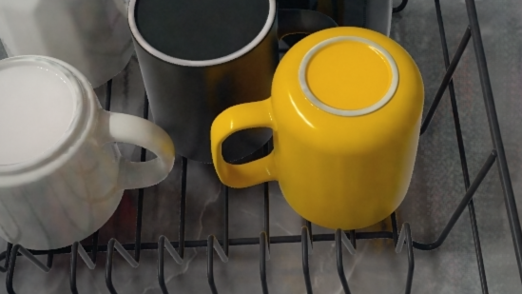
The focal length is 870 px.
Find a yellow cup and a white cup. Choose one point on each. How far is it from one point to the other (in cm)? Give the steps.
Yellow cup: at (346, 83), depth ≈ 45.0 cm
White cup: at (28, 175), depth ≈ 44.2 cm
Offset across the image ≈ 16.9 cm
Depth offset = 45.0 - 44.2 = 0.8 cm
Straight-line distance = √(offset across the image² + depth offset²) = √(16.9² + 0.8²) = 16.9 cm
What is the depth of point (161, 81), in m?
0.47
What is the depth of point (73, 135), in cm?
45.1
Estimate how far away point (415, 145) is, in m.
0.48
